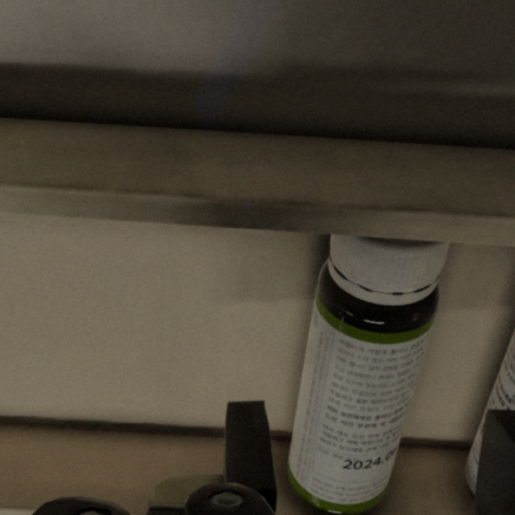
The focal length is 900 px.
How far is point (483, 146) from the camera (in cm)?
17.2
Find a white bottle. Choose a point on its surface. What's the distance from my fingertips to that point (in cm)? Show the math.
Where the fingertips would meet: pixel (367, 450), depth ≈ 17.2 cm
White bottle: pixel (346, 407), depth ≈ 18.3 cm
Ahead = object depth - fingertip depth = 18.3 - 17.2 = 1.1 cm
Right of the fingertips ≈ -0.2 cm
Down from the fingertips ≈ -0.7 cm
Total distance = sqrt(ahead^2 + right^2 + down^2) = sqrt(1.1^2 + (-0.2)^2 + (-0.7)^2) = 1.3 cm
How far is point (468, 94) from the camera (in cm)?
16.5
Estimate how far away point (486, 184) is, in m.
0.16
